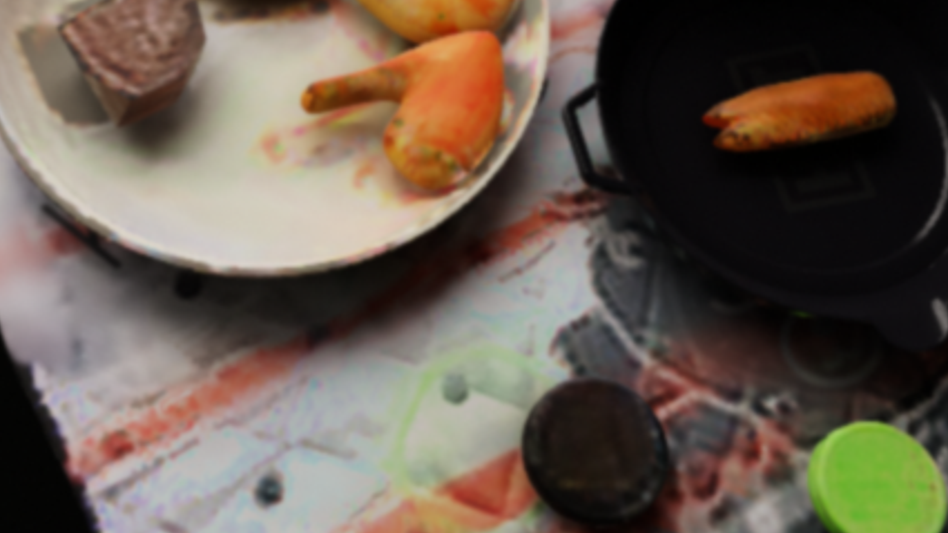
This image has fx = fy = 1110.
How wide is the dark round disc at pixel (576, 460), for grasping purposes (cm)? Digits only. 4.5
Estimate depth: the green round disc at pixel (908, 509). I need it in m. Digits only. 0.331
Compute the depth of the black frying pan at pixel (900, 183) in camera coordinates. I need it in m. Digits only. 0.382
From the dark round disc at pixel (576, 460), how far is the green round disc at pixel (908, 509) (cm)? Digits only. 10.0
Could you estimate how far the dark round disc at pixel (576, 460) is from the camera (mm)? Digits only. 333
